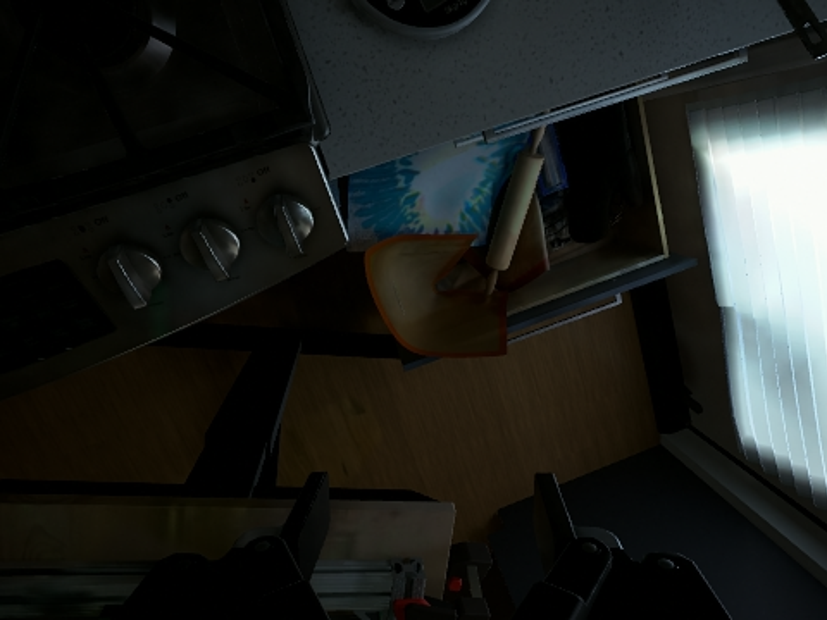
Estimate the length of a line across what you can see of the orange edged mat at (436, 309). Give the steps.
Actual size ≈ 25.4 cm
Edges: (436, 234), (436, 356)
Size in pixels = 356 - 234 = 122 px
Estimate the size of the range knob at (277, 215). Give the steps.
Actual size ≈ 4.9 cm
Edges: (261, 203), (307, 237)
Size in pixels = sqrt((307 - 261)^2 + (237 - 203)^2) = 57 px
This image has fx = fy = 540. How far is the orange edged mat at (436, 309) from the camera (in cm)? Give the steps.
Distance = focal length * actual size / size in pixels = 540 * 25.4 / 122 = 112.4 cm
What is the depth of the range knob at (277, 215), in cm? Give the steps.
Distance = focal length * actual size / size in pixels = 540 * 4.9 / 57 = 46.4 cm
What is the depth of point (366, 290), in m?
1.458
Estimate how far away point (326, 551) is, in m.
0.628
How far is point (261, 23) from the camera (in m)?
0.470
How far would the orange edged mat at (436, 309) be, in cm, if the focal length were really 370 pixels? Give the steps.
Distance = focal length * actual size / size in pixels = 370 * 25.4 / 122 = 77.0 cm
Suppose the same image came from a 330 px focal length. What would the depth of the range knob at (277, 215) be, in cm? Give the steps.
Distance = focal length * actual size / size in pixels = 330 * 4.9 / 57 = 28.4 cm
